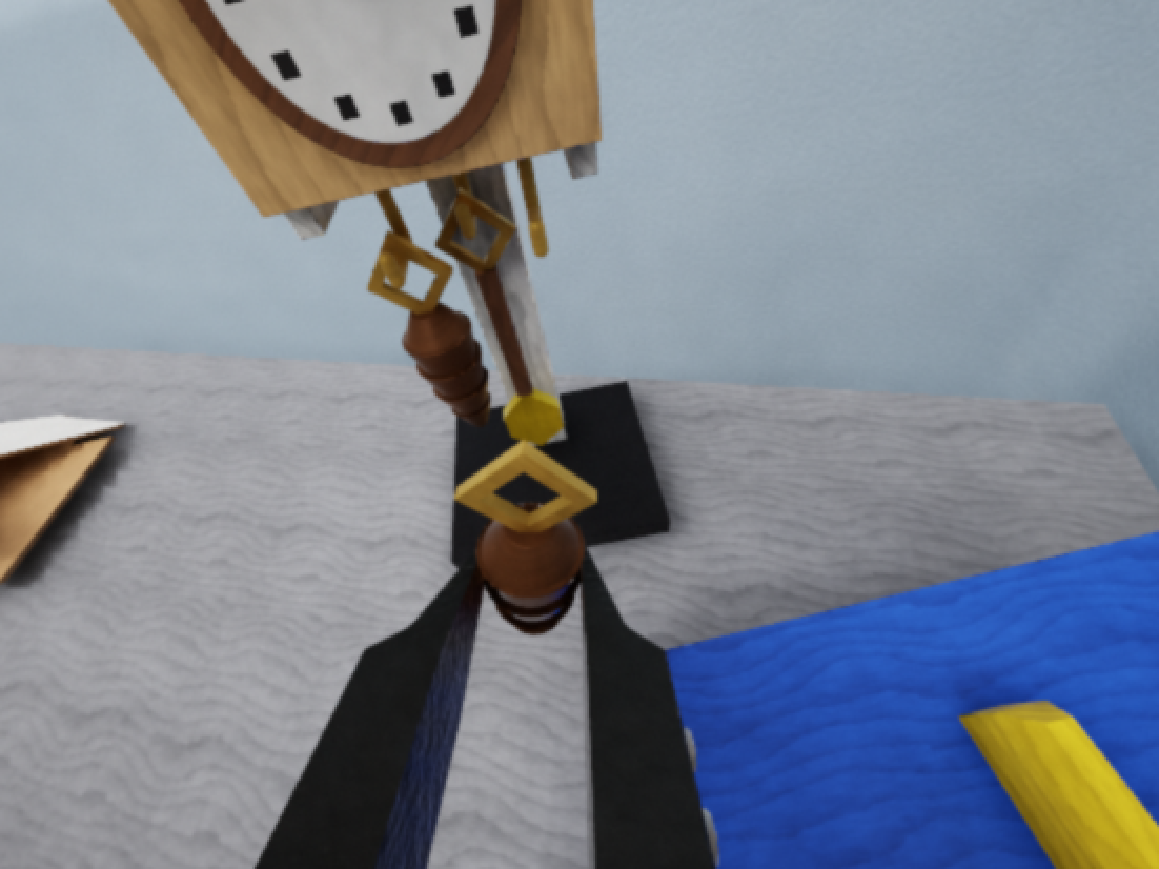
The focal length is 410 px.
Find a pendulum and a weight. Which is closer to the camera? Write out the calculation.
Pendulum: pixel (535, 411), depth ~ 18.4 cm
Weight: pixel (531, 546), depth ~ 7.7 cm
Comparison: 7.7 < 18.4
Closer: weight
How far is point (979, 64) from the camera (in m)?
0.20
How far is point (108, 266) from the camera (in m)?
0.47
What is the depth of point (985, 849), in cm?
9.0
